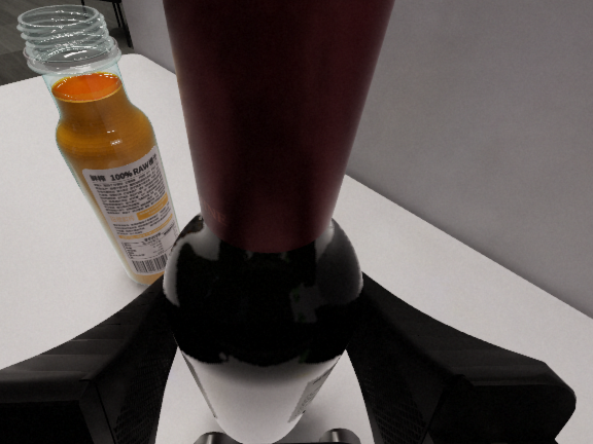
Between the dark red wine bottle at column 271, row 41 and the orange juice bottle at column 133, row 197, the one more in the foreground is the dark red wine bottle.
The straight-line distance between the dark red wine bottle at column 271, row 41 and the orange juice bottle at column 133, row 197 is 6.7 inches.
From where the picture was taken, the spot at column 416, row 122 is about 11.9 inches away.
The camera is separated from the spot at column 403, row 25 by 10.7 inches.
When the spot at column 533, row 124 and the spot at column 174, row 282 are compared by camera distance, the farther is the spot at column 533, row 124.
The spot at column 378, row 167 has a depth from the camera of 13.9 inches.
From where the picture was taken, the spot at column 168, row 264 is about 3.1 inches away.
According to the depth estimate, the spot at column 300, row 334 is 2.6 inches from the camera.
